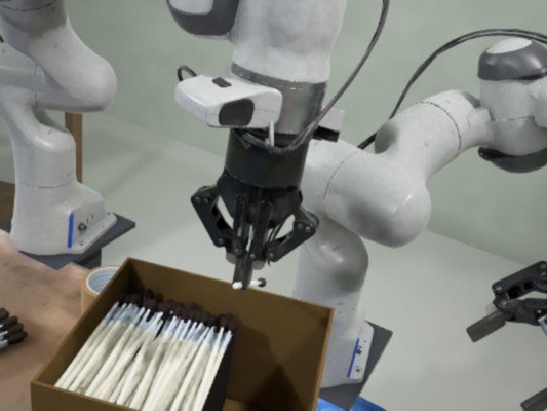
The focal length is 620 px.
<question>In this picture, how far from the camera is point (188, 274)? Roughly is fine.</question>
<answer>The depth is 34 inches.</answer>
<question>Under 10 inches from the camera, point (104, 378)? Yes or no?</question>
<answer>No.</answer>
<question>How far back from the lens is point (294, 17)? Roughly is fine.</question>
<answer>Depth: 20 inches.</answer>
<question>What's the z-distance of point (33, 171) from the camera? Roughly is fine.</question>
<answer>Approximately 45 inches.</answer>
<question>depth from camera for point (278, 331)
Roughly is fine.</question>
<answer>I'd estimate 35 inches.</answer>
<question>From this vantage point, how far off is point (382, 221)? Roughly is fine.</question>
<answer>Looks like 33 inches.</answer>
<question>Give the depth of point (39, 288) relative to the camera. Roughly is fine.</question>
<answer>Estimated at 45 inches.</answer>
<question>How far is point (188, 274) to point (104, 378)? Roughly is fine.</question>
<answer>About 8 inches apart.</answer>
